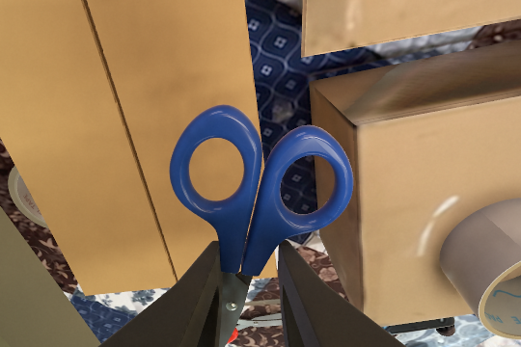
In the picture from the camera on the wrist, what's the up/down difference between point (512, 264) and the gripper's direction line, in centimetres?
5.2 cm down
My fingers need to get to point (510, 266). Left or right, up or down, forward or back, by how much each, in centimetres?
14.8 cm to the right, then 5.3 cm down, then 5.3 cm forward
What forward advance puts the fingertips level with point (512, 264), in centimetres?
About 5.3 cm
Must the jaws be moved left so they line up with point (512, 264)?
No
